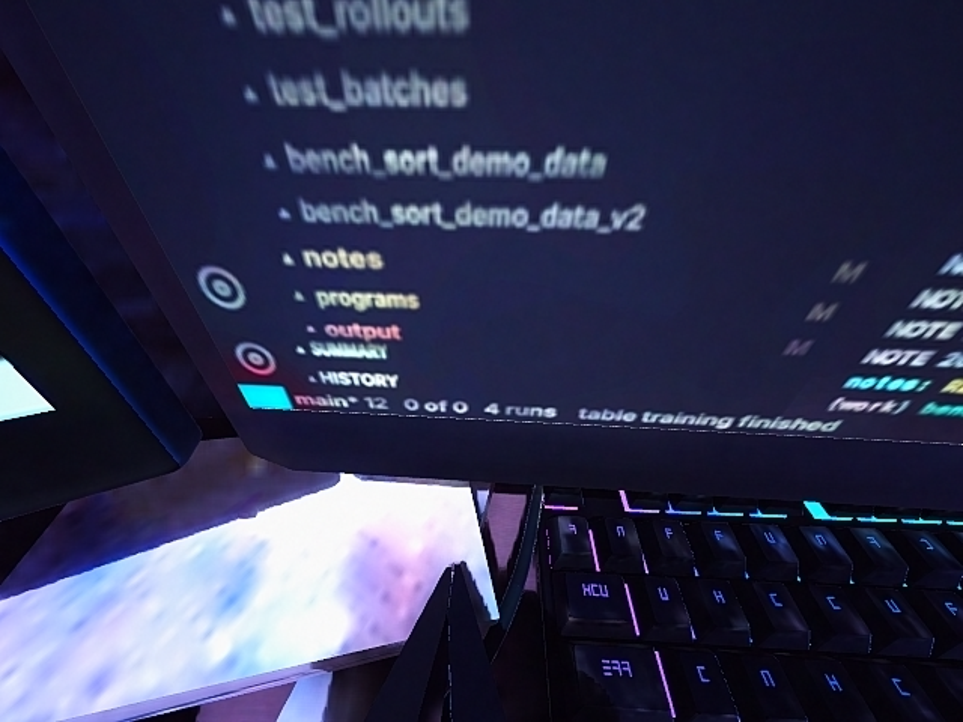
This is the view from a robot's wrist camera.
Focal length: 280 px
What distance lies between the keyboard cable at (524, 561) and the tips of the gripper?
0.032 meters
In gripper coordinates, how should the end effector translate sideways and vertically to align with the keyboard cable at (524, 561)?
right by 0.024 meters, then down by 0.014 meters
